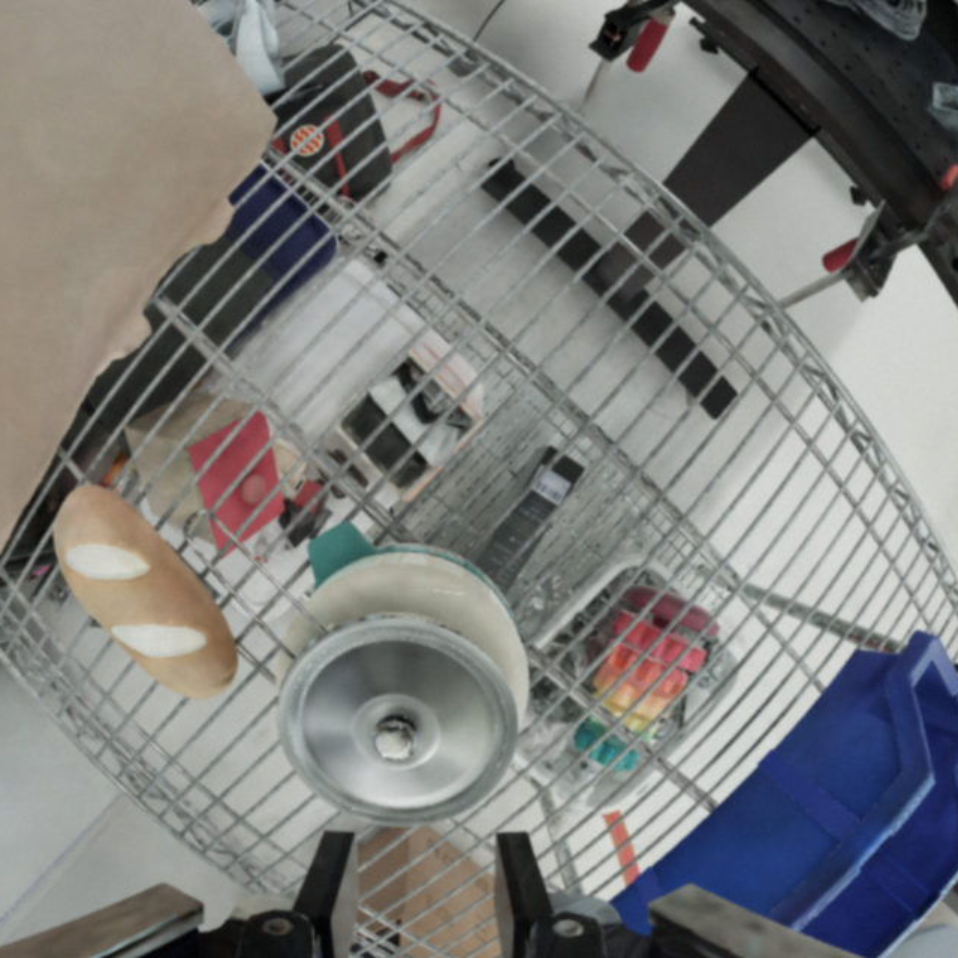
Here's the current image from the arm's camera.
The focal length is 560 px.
Estimate the distance between the fingertips and the silver pot lid located at (x=394, y=713). Measure in cm.
My estimate: 9.9cm.
How far does the camera sit from the spot at pixel (x=891, y=844)? Measure in cm.
It's about 22.7cm away.
Does reaching the brown bread loaf located at (x=104, y=556) mean moving the hand left or right?
Left, I think.
